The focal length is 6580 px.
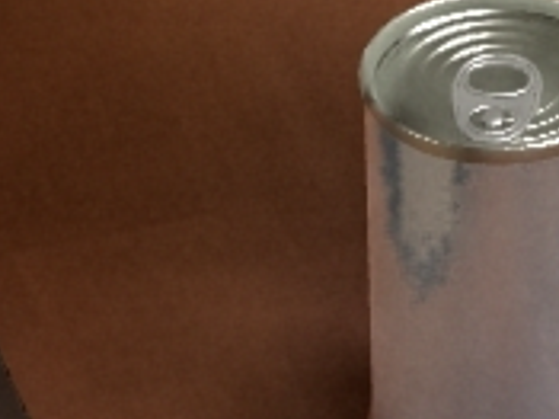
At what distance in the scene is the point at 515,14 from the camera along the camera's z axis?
128.6 centimetres

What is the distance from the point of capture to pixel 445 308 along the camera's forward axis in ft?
4.17

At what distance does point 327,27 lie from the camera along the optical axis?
4.702ft

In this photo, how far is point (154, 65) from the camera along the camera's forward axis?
1424 millimetres

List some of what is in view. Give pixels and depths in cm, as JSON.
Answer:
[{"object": "silver can", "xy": [458, 78], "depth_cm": 126.7}]

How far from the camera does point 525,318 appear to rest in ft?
4.17

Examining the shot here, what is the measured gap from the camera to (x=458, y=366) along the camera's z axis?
1.28 metres

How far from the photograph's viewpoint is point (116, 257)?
53.90 inches

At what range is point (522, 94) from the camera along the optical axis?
1263 mm
